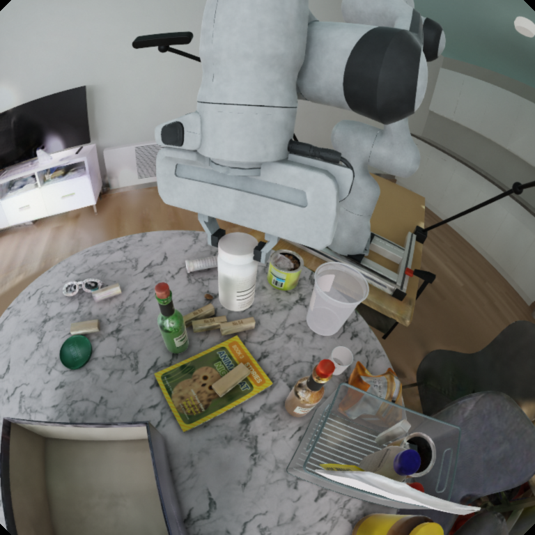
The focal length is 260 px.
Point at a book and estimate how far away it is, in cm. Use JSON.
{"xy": [205, 405], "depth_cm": 39.9}
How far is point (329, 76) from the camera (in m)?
0.174
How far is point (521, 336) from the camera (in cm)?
64.1
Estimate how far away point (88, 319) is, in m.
0.489
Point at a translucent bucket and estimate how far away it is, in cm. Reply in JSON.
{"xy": [327, 297], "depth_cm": 47.0}
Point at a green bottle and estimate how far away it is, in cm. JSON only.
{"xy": [175, 334], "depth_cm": 42.7}
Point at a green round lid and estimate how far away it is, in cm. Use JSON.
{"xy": [79, 350], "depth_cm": 42.4}
